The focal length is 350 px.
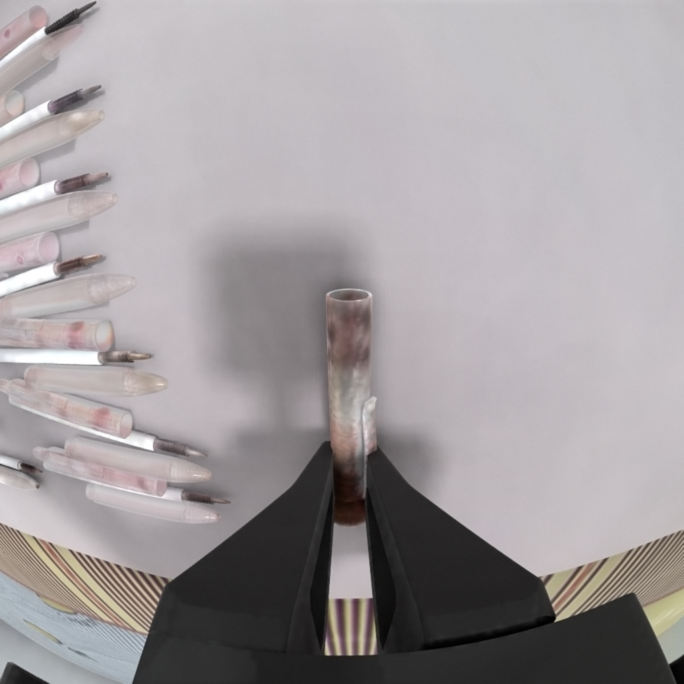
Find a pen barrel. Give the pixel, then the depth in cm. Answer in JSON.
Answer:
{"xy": [118, 386], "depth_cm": 10.3}

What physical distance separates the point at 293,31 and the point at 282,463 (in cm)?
14.5

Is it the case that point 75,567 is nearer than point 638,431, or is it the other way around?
point 638,431

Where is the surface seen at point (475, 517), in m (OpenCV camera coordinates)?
(0.062, 0.081, 0.142)

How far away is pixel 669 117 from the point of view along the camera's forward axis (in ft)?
0.230

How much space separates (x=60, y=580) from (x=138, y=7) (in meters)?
0.425

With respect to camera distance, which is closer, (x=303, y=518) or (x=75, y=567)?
(x=303, y=518)

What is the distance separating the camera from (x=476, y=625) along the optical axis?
3.2 cm

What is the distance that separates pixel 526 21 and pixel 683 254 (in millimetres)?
103

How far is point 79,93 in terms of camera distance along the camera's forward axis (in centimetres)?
6.9

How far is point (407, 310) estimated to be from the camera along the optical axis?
4.09 inches

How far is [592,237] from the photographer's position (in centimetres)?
9.2

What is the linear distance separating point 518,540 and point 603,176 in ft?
0.559

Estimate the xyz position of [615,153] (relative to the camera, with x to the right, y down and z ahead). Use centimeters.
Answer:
(8.9, -6.2, 8.0)

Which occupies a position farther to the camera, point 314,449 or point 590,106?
point 314,449

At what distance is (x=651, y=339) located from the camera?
104 mm

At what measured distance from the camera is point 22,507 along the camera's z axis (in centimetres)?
16.4

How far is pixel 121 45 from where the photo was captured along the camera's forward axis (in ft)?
0.221
